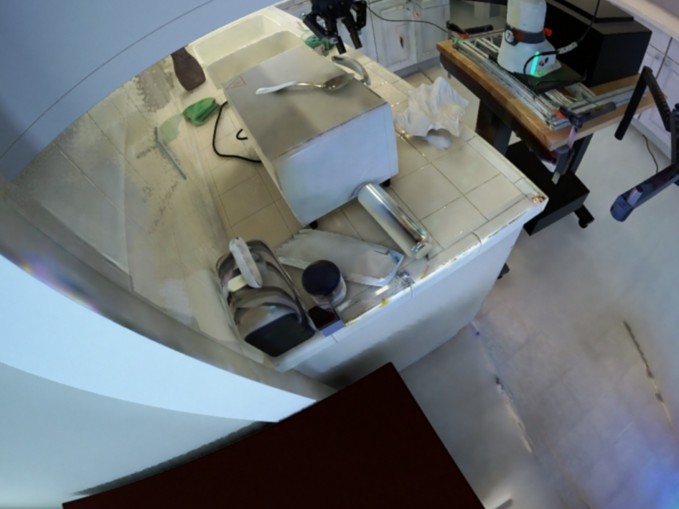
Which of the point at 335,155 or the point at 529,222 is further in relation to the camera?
the point at 529,222

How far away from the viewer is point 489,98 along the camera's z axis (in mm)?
918

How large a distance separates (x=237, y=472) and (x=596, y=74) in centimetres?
152.8

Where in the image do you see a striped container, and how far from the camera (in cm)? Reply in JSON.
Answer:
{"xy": [278, 321], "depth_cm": 45.5}

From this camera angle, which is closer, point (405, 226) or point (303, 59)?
point (405, 226)

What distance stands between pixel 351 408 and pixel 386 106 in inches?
24.18

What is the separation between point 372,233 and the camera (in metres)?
0.625

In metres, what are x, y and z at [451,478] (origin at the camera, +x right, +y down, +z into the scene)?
(0.234, 0.474, 0.566)

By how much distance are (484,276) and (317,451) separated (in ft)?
1.979

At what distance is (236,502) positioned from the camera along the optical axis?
24.10 inches

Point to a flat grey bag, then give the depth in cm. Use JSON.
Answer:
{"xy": [347, 253], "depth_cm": 58.2}

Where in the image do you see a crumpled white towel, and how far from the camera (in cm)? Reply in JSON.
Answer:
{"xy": [446, 112], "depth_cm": 70.7}

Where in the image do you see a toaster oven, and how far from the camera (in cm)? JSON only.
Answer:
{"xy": [331, 138], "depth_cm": 50.5}

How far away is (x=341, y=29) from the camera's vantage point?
5.879 feet

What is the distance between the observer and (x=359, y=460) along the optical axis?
0.626m

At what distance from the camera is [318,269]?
53.7cm

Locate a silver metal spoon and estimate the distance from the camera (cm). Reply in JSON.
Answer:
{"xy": [335, 81], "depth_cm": 55.5}

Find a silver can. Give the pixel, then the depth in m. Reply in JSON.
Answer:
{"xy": [418, 241], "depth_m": 0.541}

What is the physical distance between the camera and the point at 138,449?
0.530m

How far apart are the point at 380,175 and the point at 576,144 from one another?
130.6 cm

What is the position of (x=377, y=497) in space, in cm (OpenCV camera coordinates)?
(8.0, 51.8, 57.7)

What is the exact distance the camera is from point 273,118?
54.0cm

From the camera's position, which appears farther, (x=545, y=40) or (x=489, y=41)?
(x=489, y=41)
